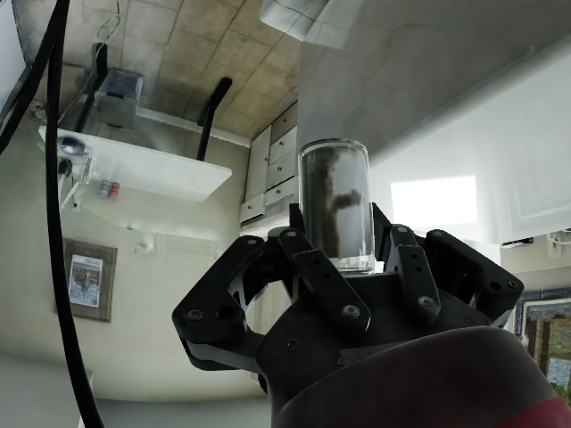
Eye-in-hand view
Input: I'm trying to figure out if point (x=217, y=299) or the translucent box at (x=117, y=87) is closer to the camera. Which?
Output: point (x=217, y=299)
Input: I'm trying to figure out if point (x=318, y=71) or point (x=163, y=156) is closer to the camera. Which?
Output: point (x=318, y=71)
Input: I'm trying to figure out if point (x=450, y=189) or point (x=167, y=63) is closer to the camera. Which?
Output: point (x=450, y=189)
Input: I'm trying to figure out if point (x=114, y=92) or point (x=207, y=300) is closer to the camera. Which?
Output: point (x=207, y=300)
